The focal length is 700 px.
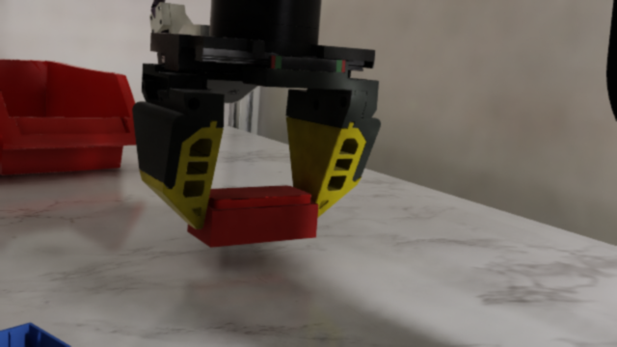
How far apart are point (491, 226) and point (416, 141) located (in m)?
0.235

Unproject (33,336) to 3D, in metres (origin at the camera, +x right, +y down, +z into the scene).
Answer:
(-0.089, 0.053, 0.226)

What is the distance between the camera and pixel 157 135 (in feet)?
1.094

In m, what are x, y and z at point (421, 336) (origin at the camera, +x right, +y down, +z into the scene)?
(0.050, 0.071, 0.304)

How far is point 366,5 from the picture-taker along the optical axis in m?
0.790

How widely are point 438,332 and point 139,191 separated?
28.5 cm

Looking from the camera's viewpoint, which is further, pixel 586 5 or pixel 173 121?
pixel 586 5

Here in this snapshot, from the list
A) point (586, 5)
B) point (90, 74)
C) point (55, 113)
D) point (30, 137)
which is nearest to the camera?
point (30, 137)

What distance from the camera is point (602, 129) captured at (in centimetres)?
56.8

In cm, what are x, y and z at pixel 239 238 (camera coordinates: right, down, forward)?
(-3.6, 3.4, 36.0)

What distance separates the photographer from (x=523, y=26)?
623 mm

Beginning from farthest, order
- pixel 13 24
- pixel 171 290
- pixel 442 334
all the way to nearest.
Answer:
pixel 13 24 → pixel 171 290 → pixel 442 334

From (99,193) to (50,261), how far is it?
153 mm

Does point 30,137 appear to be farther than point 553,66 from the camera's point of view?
No

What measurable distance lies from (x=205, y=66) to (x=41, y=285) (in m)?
0.129

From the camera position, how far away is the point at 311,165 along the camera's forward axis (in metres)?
0.389

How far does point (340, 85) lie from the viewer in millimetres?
355

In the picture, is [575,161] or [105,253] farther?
[575,161]

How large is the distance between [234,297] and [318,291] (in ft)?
0.144

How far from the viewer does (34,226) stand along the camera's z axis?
41.2 centimetres

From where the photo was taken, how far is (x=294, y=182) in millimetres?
405

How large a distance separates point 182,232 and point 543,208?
1.122 feet

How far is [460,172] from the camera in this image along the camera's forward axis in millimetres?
690
